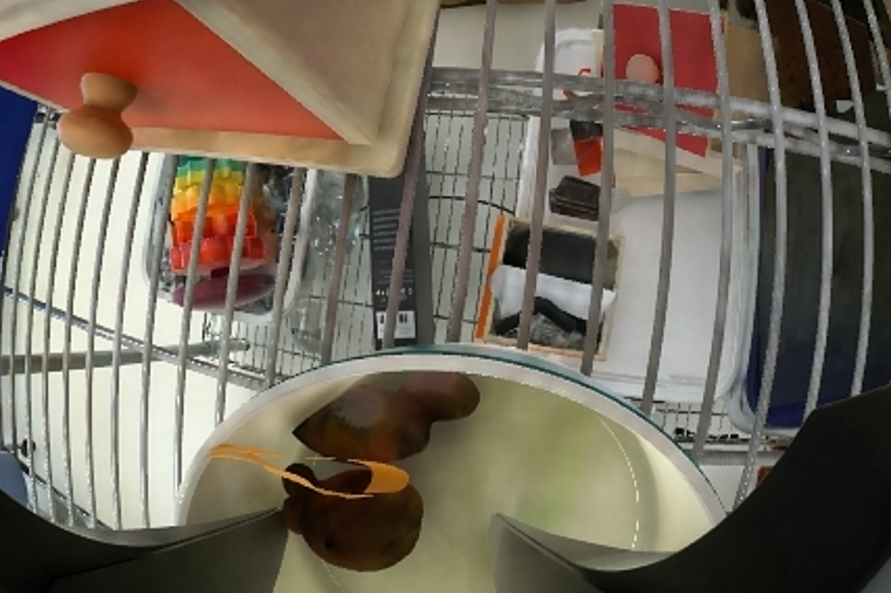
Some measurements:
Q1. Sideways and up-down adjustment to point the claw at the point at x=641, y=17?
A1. 7.0 inches right, then 7.0 inches up

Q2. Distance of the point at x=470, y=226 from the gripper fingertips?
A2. 3.5 inches

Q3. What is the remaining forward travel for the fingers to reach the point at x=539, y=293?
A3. 13.4 inches

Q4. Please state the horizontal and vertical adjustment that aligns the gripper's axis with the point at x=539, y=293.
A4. 5.2 inches right, then 3.3 inches down

